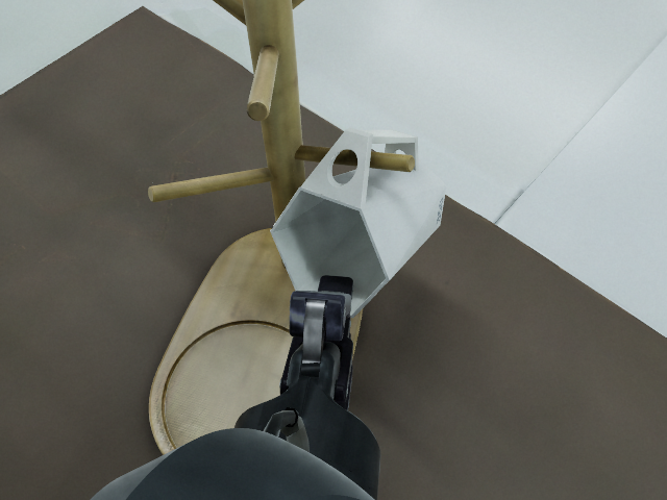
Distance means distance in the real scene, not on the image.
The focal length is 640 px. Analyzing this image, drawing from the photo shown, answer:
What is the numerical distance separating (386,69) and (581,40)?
0.22 meters

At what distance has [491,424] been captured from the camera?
47.2 centimetres

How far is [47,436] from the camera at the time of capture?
45.9cm

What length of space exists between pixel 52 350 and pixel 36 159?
201 millimetres

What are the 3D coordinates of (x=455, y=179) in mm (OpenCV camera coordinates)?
(114, -65, 593)

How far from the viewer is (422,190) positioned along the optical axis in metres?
0.41

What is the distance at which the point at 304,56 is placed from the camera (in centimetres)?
68.1

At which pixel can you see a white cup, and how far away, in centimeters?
[356, 231], 46.0 centimeters

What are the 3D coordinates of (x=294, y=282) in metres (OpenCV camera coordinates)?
(-0.025, 0.021, 0.414)

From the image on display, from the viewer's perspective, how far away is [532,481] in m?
0.45

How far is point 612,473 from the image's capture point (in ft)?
1.50

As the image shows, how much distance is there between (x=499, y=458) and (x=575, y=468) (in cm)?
5.4

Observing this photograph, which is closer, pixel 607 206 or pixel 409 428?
pixel 409 428

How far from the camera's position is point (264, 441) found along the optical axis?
134 mm

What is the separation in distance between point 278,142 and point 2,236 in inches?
11.93

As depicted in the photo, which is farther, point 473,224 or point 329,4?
point 329,4

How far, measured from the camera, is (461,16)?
2.363ft

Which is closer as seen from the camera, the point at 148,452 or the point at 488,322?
the point at 148,452
